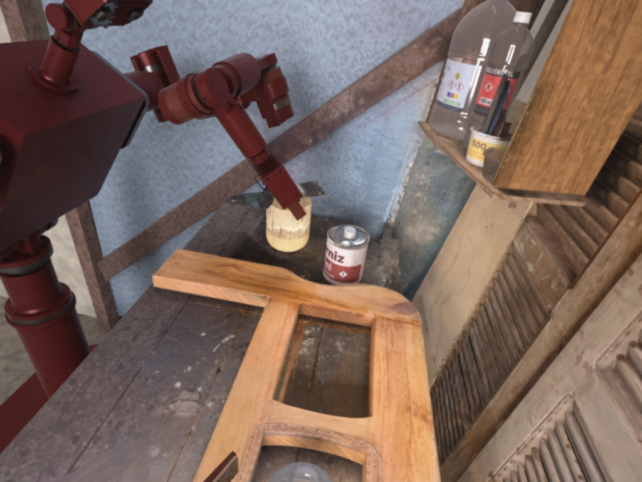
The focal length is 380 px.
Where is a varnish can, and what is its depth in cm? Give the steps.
Position in the image: (342, 260)
Edges: (325, 253), (365, 257)
Apparent size = √((365 - 325)² + (257 - 253)²) = 40 px
Physical size ≈ 10.3 cm
Depth = focal length × physical size / apparent size = 380 × 10.3 / 40 = 97.9 cm
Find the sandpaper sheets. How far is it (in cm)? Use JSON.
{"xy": [488, 121], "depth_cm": 76.4}
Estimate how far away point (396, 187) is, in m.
1.272
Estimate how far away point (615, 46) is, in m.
0.556
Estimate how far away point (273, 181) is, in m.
0.640
